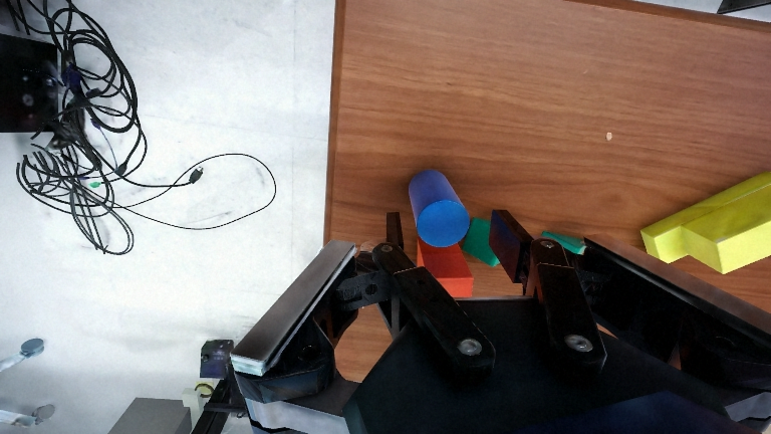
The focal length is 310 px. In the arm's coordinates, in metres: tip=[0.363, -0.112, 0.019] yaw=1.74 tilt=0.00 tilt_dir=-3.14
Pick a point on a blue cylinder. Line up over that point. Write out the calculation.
Blue cylinder: at (430, 192)
Where the gripper would land: (442, 222)
Offset right in the picture ≈ -0.005 m
Offset up in the picture ≈ 0.012 m
Picture right, in the arm's axes = (cos(yaw), sin(yaw)) = (cos(1.74), sin(1.74)) = (-0.168, 0.986)
Picture up, in the arm's axes = (-sin(yaw), cos(yaw)) = (-0.986, -0.168)
Move = offset right * picture right + offset up * picture up = -0.005 * (-0.168, 0.986) + 0.012 * (-0.986, -0.168) = (-0.011, -0.007) m
Target = tip + move = (0.363, -0.112) + (-0.011, -0.007) = (0.352, -0.119) m
Length of the move = sqrt((-0.011)^2 + (-0.007)^2) = 0.013 m
Lined up before the move (within 0.02 m)? 0.013 < 0.02, so yes
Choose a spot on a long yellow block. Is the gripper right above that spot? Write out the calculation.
Long yellow block: at (670, 237)
Where the gripper would land: (442, 222)
Offset right in the picture ≈ 0.180 m
Offset up in the picture ≈ -0.040 m
Picture right, in the arm's axes = (cos(yaw), sin(yaw)) = (cos(1.74), sin(1.74)) = (-0.168, 0.986)
Picture up, in the arm's axes = (-sin(yaw), cos(yaw)) = (-0.986, -0.168)
Move = offset right * picture right + offset up * picture up = 0.180 * (-0.168, 0.986) + (-0.040) * (-0.986, -0.168) = (0.009, 0.184) m
Target = tip + move = (0.363, -0.112) + (0.009, 0.184) = (0.372, 0.072) m
Length of the move = sqrt(0.009^2 + 0.184^2) = 0.184 m
Lined up (within 0.02 m)? 0.184 >= 0.02, so no
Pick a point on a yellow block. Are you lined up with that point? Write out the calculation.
Yellow block: at (731, 245)
Where the gripper would land: (442, 222)
Offset right in the picture ≈ 0.192 m
Offset up in the picture ≈ -0.031 m
Picture right, in the arm's axes = (cos(yaw), sin(yaw)) = (cos(1.74), sin(1.74)) = (-0.168, 0.986)
Picture up, in the arm's axes = (-sin(yaw), cos(yaw)) = (-0.986, -0.168)
Move = offset right * picture right + offset up * picture up = 0.192 * (-0.168, 0.986) + (-0.031) * (-0.986, -0.168) = (-0.002, 0.195) m
Target = tip + move = (0.363, -0.112) + (-0.002, 0.195) = (0.361, 0.083) m
Length of the move = sqrt((-0.002)^2 + 0.195^2) = 0.195 m
Lined up (within 0.02 m)? 0.195 >= 0.02, so no
